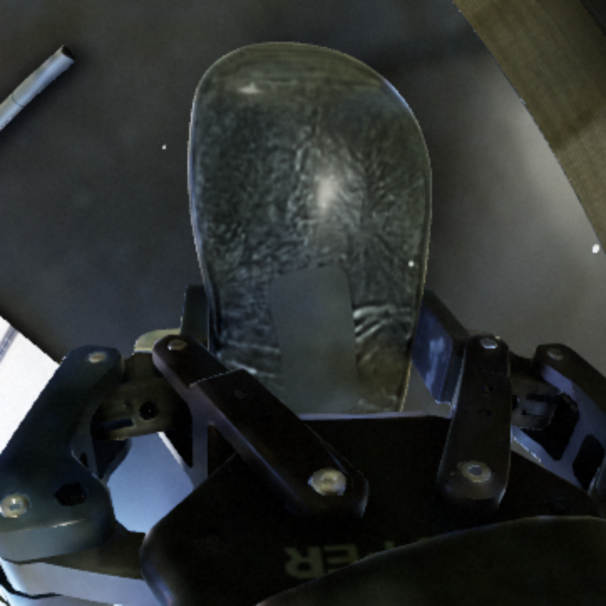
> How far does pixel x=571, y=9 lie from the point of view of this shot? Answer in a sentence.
The range from the camera to pixel x=571, y=9 is 29.6 inches.
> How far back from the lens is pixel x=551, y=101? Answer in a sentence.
The photo places pixel x=551, y=101 at a depth of 32.4 inches.
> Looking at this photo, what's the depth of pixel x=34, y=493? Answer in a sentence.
Looking through the camera, pixel x=34, y=493 is about 2.8 inches away.
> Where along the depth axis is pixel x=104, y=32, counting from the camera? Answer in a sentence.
Pixel x=104, y=32 is at a depth of 7.1 inches.
